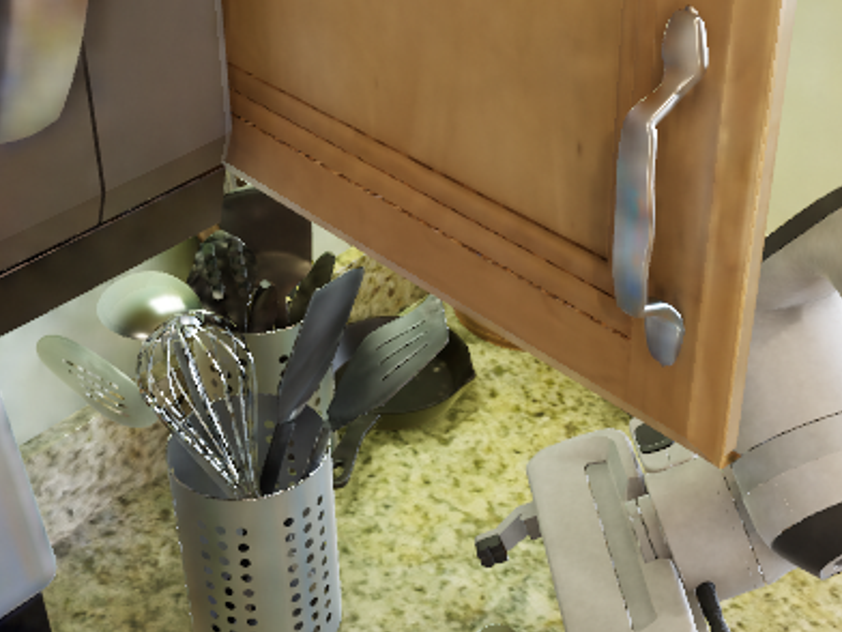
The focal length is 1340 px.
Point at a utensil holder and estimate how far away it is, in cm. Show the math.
Pixel: (213, 562)
Endpoints: (180, 556), (336, 532)
Size in pixels = sqrt((336 - 180)**2 + (556 - 532)**2) = 158 px
Real size ~ 11.5 cm
Distance from the camera = focal length * real size / size in pixels = 1340 * 11.5 / 158 = 97.5 cm
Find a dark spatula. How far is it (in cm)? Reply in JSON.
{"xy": [303, 377], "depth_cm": 98.4}
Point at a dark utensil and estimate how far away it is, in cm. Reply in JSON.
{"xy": [233, 276], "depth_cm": 104.6}
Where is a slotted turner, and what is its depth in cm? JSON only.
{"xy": [355, 383], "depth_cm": 95.9}
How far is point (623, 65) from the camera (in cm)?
42.8
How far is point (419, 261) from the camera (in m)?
0.545
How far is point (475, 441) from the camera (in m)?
1.250
